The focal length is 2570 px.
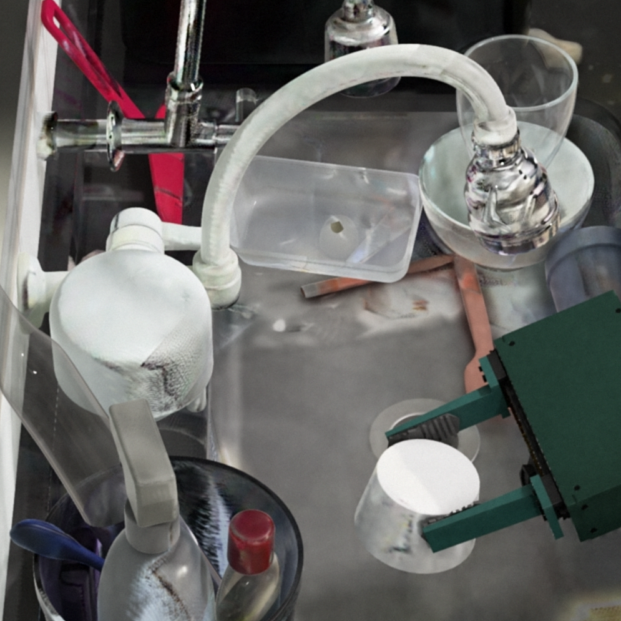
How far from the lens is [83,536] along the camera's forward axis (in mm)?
1616

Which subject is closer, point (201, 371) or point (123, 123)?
point (201, 371)

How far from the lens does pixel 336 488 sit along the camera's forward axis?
6.367 feet

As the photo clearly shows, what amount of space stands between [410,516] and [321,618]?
0.744 feet

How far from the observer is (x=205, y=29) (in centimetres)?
205.4

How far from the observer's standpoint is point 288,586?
163.9 centimetres

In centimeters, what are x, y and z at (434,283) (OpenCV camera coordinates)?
(10.2, -2.2, 210.2)

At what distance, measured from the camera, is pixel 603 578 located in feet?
6.172

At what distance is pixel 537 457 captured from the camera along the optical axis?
164.9 centimetres

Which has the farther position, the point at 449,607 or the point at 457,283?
the point at 457,283

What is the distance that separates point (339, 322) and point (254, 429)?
0.135 metres

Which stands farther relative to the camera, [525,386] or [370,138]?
[370,138]

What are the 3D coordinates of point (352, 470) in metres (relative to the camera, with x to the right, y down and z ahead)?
(0.032, 0.122, 1.954)

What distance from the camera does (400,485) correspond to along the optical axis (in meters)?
1.663

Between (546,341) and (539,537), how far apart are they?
0.260m

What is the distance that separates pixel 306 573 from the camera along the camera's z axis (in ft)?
6.173

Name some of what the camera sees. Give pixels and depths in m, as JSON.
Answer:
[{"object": "white faucet", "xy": [498, 195], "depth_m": 1.568}, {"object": "clear plastic container", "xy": [298, 236], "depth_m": 2.117}]

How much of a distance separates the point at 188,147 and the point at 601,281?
36.1 centimetres
